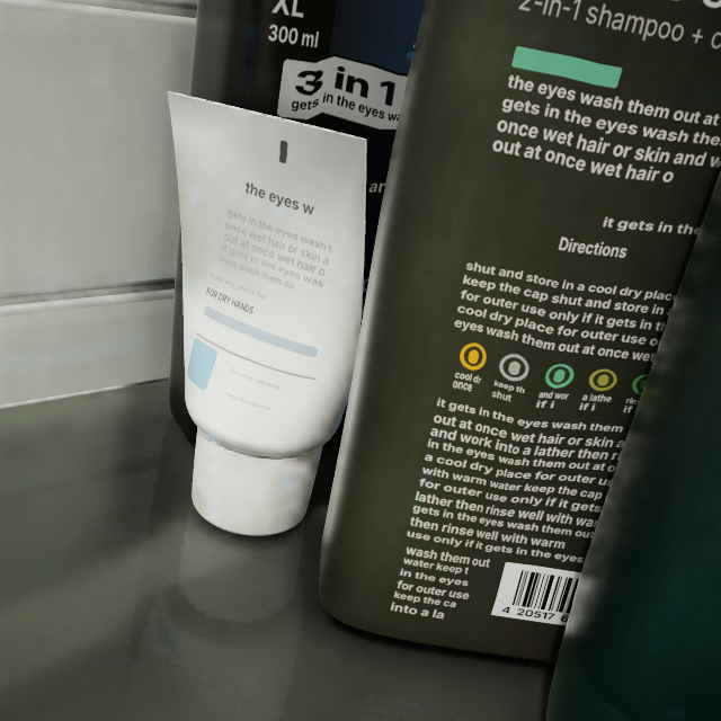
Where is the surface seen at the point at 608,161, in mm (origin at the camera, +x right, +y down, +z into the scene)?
(38, -31, 141)

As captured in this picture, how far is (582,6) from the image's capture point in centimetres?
13.2

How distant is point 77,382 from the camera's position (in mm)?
251

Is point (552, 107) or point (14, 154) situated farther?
point (14, 154)

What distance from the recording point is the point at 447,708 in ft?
0.565

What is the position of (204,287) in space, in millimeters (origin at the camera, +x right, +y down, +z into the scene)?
(-34, -16, 196)

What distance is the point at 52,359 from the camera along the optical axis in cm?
24.3

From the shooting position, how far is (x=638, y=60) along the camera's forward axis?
134 mm

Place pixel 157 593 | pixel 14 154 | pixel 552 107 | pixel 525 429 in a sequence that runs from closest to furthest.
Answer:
1. pixel 552 107
2. pixel 525 429
3. pixel 157 593
4. pixel 14 154

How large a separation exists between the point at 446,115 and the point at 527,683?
11.3cm

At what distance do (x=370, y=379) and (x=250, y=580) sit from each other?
0.060 m

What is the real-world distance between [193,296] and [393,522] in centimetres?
6.8

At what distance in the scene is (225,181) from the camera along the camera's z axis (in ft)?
0.611

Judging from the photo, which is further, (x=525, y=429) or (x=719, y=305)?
(x=525, y=429)

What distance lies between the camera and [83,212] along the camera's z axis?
0.230 m

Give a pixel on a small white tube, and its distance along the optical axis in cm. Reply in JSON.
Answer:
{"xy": [288, 340], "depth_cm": 18.8}

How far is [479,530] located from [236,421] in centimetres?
5.7

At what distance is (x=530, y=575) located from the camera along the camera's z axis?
0.173 metres
